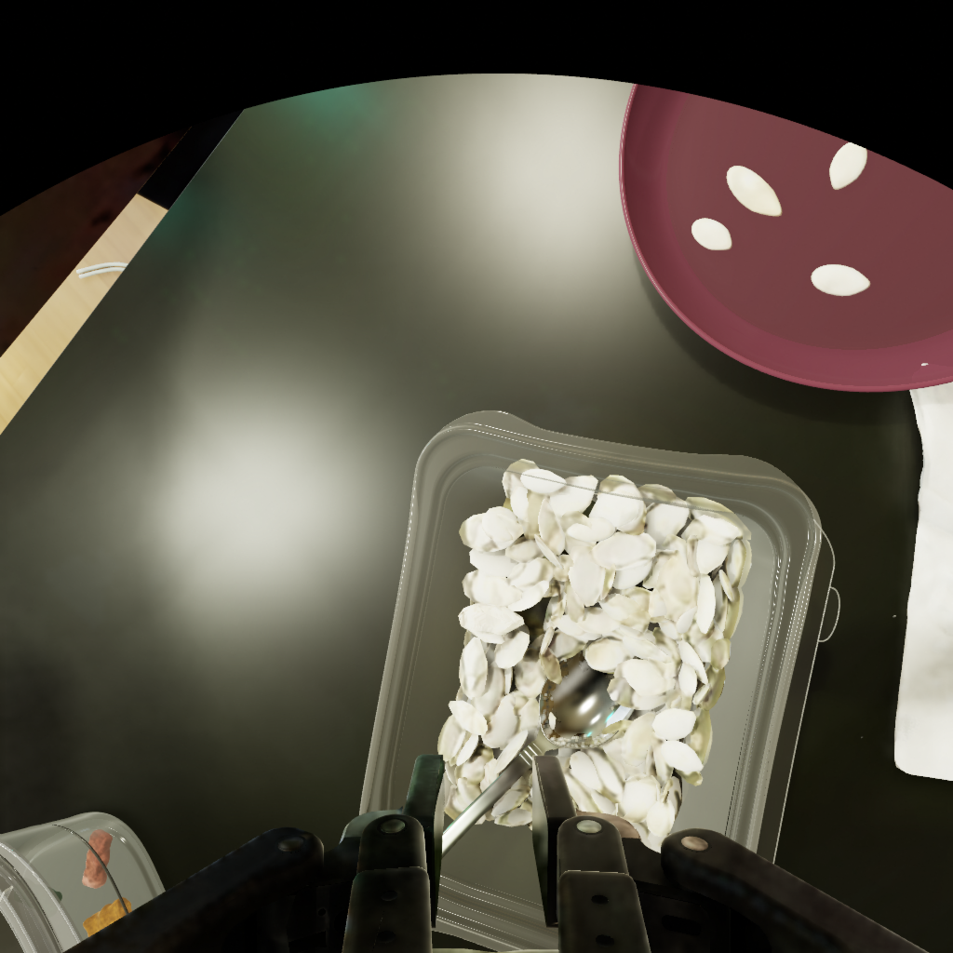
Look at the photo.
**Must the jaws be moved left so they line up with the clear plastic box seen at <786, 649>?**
nope

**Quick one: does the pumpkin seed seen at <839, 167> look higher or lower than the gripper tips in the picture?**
higher

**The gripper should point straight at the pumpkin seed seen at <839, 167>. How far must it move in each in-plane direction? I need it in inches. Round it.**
right by 5 inches and up by 8 inches

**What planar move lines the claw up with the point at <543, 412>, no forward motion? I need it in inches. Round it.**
right by 1 inch and up by 5 inches

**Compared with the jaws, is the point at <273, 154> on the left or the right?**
left

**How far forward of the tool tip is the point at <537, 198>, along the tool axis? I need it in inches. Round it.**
4 inches

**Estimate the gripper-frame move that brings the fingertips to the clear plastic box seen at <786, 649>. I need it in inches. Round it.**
right by 4 inches, up by 1 inch and forward by 1 inch

